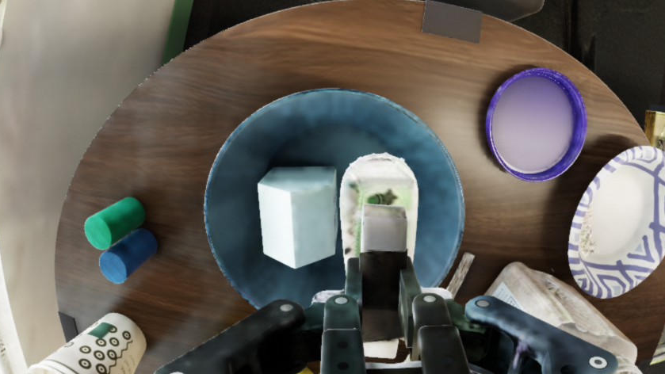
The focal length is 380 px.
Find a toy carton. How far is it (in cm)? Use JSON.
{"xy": [286, 194], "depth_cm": 22.3}
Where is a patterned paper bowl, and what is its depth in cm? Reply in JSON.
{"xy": [629, 198], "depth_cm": 31.1}
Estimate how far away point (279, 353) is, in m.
0.119
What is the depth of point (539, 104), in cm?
29.3
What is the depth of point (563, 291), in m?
0.275
